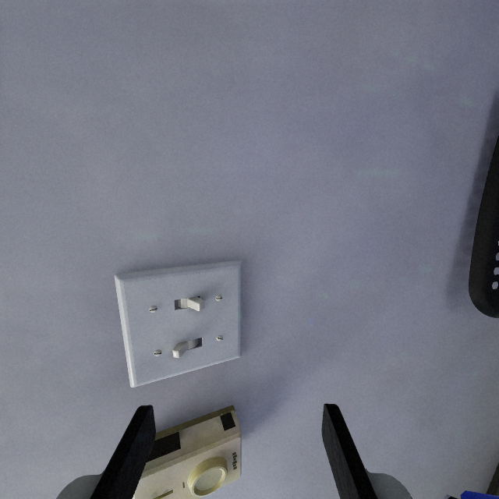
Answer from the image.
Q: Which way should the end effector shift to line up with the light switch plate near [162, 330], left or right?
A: left
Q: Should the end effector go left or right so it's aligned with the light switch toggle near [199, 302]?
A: left
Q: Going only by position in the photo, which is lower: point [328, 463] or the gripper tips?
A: point [328, 463]
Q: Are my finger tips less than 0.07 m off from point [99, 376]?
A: no
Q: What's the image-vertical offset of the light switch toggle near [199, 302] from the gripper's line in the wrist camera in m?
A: 0.014 m up
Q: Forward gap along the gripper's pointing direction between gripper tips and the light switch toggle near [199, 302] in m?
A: approx. 0.086 m
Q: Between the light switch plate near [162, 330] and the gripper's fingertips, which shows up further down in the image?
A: the gripper's fingertips
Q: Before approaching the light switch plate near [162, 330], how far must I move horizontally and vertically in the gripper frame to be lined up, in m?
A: 0.076 m left, then 0.013 m down
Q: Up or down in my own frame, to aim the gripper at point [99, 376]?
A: down
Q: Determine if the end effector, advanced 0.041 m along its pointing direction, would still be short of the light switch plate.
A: yes
